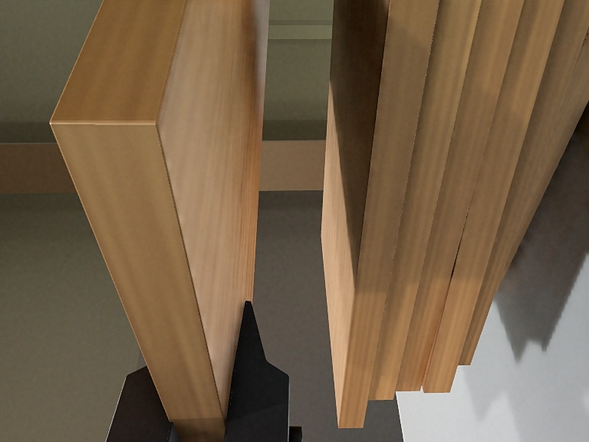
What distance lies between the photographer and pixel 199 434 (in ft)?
0.40

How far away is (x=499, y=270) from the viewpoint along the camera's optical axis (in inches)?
8.40

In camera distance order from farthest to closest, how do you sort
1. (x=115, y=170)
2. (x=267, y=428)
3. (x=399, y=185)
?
1. (x=399, y=185)
2. (x=267, y=428)
3. (x=115, y=170)

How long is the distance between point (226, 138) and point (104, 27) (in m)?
0.05

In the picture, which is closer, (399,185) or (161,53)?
(161,53)

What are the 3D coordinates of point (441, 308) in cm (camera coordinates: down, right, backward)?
(3.2, 5.4, -21.3)

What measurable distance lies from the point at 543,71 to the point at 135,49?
0.12 m

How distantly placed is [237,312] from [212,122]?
0.192ft

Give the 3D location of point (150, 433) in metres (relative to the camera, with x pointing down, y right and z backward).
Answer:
(0.042, -0.029, -0.114)

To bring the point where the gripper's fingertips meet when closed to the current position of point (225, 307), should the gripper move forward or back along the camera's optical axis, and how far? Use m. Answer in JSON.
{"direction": "back", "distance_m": 0.044}

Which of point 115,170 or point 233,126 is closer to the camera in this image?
point 115,170

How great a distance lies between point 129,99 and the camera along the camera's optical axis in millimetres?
62

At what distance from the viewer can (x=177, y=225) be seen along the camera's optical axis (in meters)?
0.07

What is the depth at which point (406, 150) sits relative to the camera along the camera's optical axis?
6.21 inches

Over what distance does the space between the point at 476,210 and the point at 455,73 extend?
0.05m

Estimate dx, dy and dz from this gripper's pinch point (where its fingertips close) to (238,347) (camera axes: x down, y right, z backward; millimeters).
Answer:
(8, 6, 25)

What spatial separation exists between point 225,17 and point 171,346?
0.07m

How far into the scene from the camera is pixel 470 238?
190 mm

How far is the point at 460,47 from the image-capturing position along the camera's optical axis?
143 mm

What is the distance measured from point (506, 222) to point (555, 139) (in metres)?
0.06

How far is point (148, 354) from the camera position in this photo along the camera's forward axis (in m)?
0.10

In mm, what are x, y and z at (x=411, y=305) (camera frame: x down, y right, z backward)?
(31, 42, -208)

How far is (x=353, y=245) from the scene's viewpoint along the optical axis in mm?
198

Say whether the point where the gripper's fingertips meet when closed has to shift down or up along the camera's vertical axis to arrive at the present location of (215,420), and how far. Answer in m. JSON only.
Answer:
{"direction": "down", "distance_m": 0.018}

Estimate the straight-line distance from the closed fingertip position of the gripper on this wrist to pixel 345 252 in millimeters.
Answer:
73

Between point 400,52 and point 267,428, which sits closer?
point 267,428

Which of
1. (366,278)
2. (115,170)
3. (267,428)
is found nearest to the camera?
(115,170)
